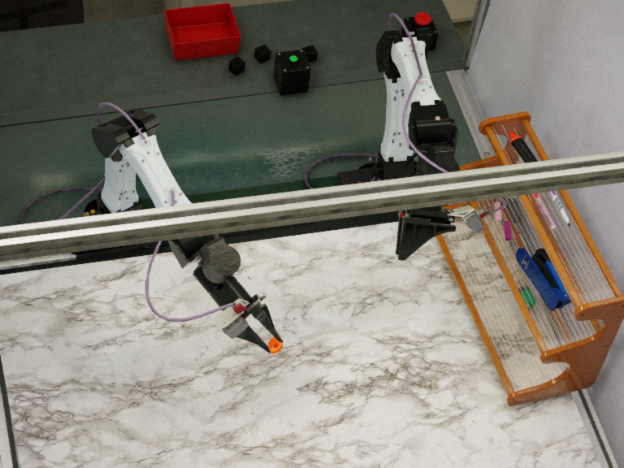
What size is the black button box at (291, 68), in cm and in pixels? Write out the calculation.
Actual size ~ 10.0 cm
Opposite edges: (289, 51), (294, 94)
Size in pixels = sqrt((294 - 289)**2 + (94 - 51)**2) = 43 px
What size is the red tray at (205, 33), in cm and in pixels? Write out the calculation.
Actual size ~ 16.7 cm
Opposite edges: (167, 35), (237, 27)
Size in pixels = sqrt((237 - 167)**2 + (35 - 27)**2) = 70 px
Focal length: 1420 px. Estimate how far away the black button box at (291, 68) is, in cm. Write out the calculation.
Distance = focal length * actual size / size in pixels = 1420 * 10.0 / 43 = 330.2 cm
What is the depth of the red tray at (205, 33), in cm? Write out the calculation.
Distance = focal length * actual size / size in pixels = 1420 * 16.7 / 70 = 338.8 cm
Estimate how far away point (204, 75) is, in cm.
332.1
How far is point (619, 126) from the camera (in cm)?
267.7
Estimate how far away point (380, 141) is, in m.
3.245
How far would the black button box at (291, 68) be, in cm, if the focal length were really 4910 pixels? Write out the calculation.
Distance = focal length * actual size / size in pixels = 4910 * 10.0 / 43 = 1141.9 cm
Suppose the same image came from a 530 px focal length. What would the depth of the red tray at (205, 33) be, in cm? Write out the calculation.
Distance = focal length * actual size / size in pixels = 530 * 16.7 / 70 = 126.4 cm
